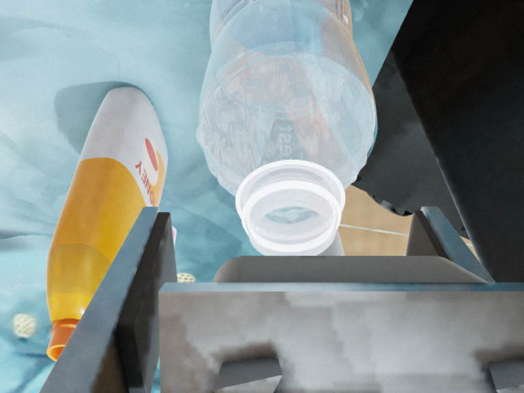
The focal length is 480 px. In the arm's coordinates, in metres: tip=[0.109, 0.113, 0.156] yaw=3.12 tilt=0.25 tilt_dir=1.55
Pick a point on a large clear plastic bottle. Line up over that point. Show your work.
Large clear plastic bottle: pixel (290, 114)
Where the gripper would land: (282, 116)
Offset right in the picture ≈ 0.003 m
Offset up in the picture ≈ 0.000 m
Picture right, in the arm's axes = (cos(yaw), sin(yaw)) = (cos(3.12), sin(3.12)) = (-1.000, 0.022)
Picture up, in the arm's axes = (-sin(yaw), cos(yaw)) = (-0.022, -1.000)
Move = offset right * picture right + offset up * picture up = 0.003 * (-1.000, 0.022) + 0.000 * (-0.022, -1.000) = (-0.003, 0.000) m
Goal = tip + move = (0.109, 0.113) + (-0.003, 0.000) = (0.106, 0.113) m
Distance to move = sqrt((-0.003)^2 + 0.000^2) = 0.003 m
Lined up before the move (within 0.02 m)? 0.003 < 0.02, so yes
